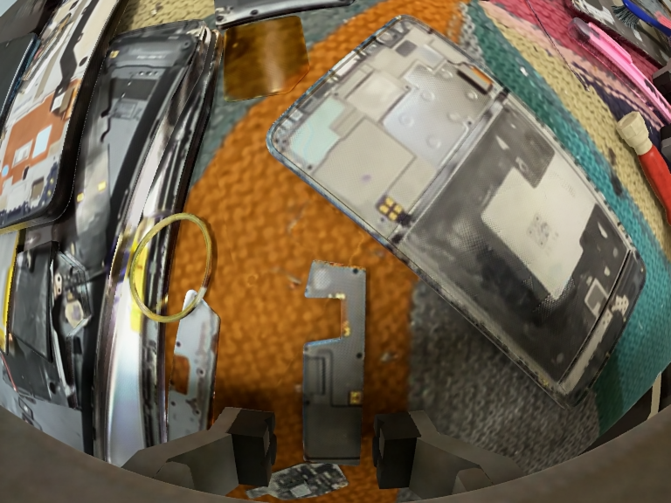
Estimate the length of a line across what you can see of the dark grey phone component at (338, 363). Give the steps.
Actual size ≈ 1.7 cm
Edges: (303, 362), (364, 364)
Size in the image = √((364 − 303)² + (364 − 362)²) = 61 px
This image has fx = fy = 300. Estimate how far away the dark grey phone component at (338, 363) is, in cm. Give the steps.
Depth = focal length × actual size ÷ size in the image = 300 × 1.7 ÷ 61 = 8.4 cm
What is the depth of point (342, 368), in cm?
8.2
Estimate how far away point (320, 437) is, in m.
0.081
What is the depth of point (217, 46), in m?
0.083
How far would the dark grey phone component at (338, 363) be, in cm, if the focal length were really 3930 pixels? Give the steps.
Depth = focal length × actual size ÷ size in the image = 3930 × 1.7 ÷ 61 = 109.5 cm
